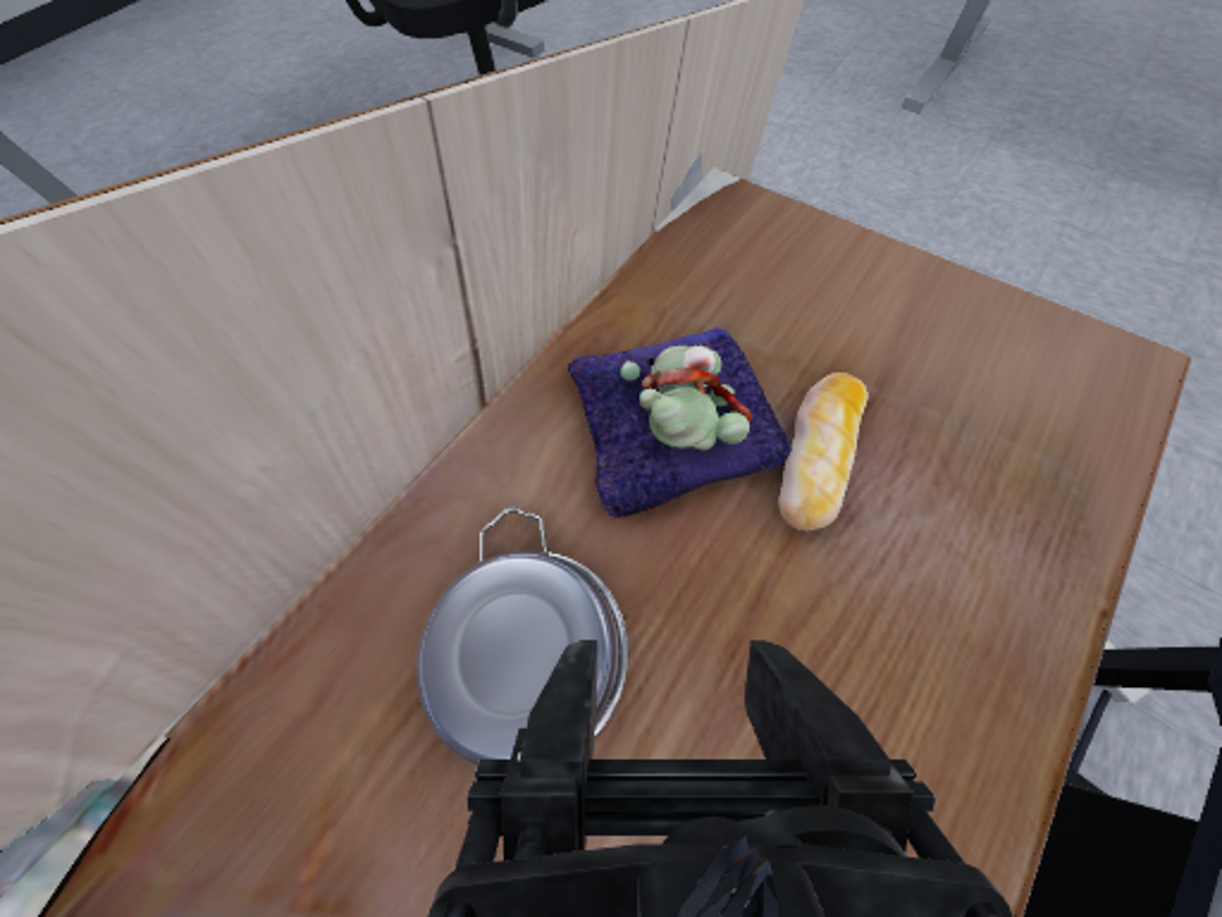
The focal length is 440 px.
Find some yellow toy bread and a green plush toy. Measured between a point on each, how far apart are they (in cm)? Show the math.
Yellow toy bread: pixel (831, 454), depth ~ 22.9 cm
Green plush toy: pixel (695, 423), depth ~ 22.3 cm
Difference across the image ~ 7.3 cm
Depth difference = 22.9 - 22.3 = 0.6 cm
Straight-line distance = sqrt(difference across the image**2 + depth difference**2) = sqrt(7.3**2 + 0.6**2) = 7.3 cm
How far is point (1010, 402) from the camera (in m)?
0.268
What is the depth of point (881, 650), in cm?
21.6
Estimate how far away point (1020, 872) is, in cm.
18.0
